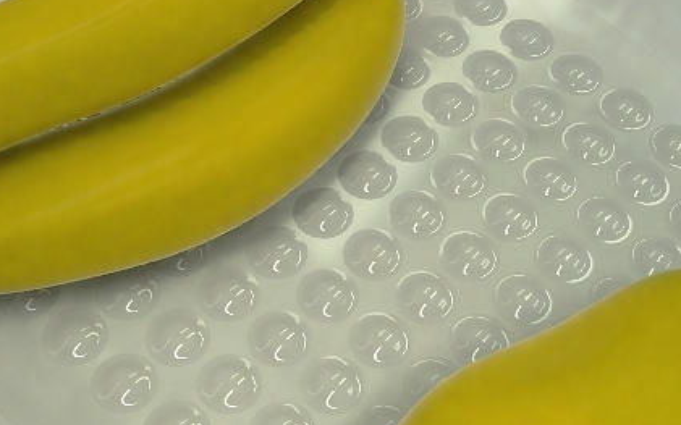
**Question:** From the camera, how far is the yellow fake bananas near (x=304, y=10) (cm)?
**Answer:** 35.9 centimetres

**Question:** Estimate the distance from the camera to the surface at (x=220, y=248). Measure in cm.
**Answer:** 36.1 centimetres

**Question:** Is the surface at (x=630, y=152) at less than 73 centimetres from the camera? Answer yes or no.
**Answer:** yes

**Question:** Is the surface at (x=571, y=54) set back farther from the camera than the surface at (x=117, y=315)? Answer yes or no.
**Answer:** yes

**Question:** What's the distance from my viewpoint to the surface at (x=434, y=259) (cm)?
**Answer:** 36.2 centimetres

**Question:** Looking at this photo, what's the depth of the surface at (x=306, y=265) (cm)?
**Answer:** 35.9 centimetres

